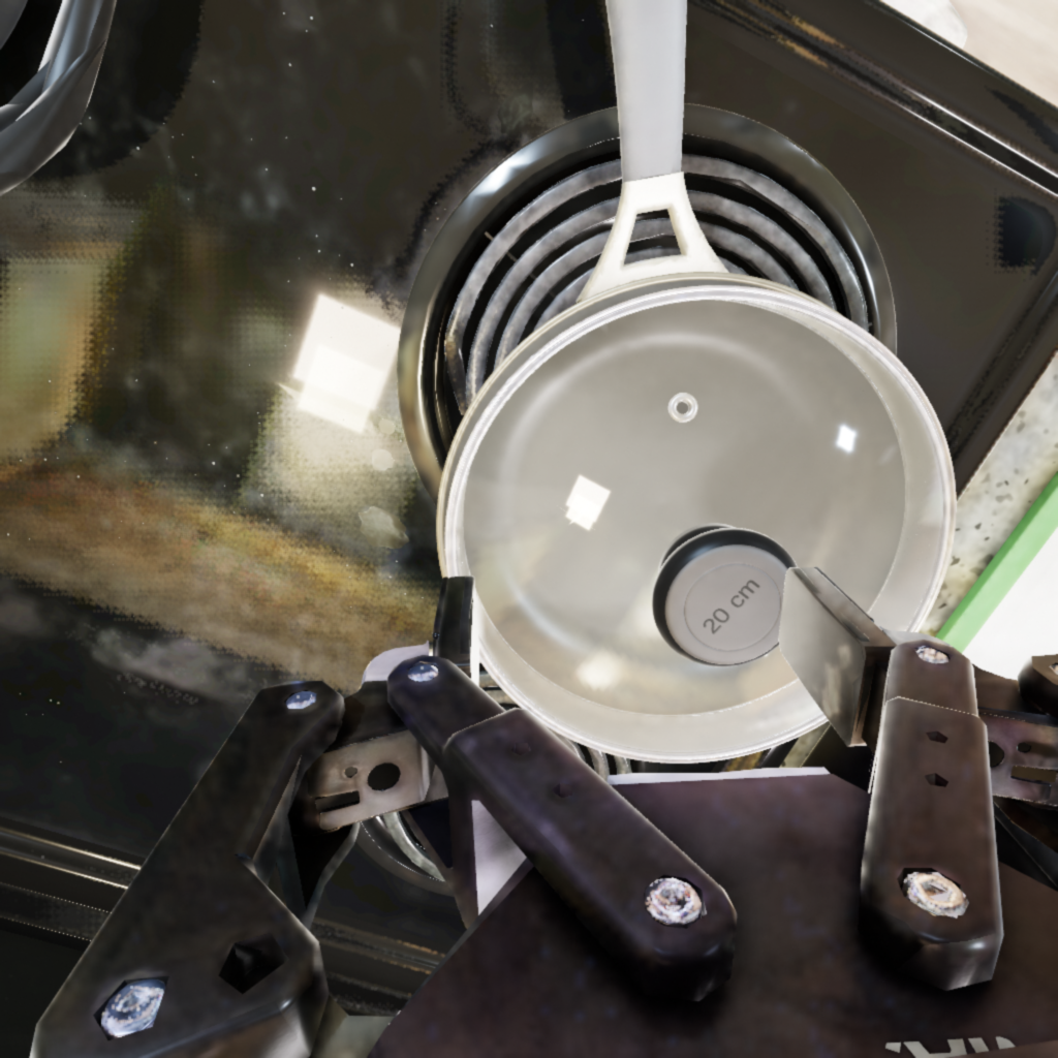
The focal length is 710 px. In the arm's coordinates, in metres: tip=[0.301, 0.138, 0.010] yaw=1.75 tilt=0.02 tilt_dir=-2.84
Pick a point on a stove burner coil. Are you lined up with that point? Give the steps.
Stove burner coil: at (519, 319)
Spot straight below the gripper: (580, 481)
Offset right in the picture ≈ -0.020 m
Offset up in the picture ≈ 0.053 m
Picture right, in the arm's axes = (cos(yaw), sin(yaw)) = (cos(1.75), sin(1.75)) = (-0.178, 0.984)
Picture up, in the arm's axes = (-sin(yaw), cos(yaw)) = (-0.984, -0.178)
Move = offset right × picture right + offset up × picture up = -0.020 × (-0.178, 0.984) + 0.053 × (-0.984, -0.178) = (-0.049, -0.029) m
Target = tip + move = (0.301, 0.138) + (-0.049, -0.029) = (0.252, 0.109) m
Length of the move = √((-0.049)² + (-0.029)²) = 0.057 m
Lined up (within 0.02 m)? 0.057 ≥ 0.02, so no
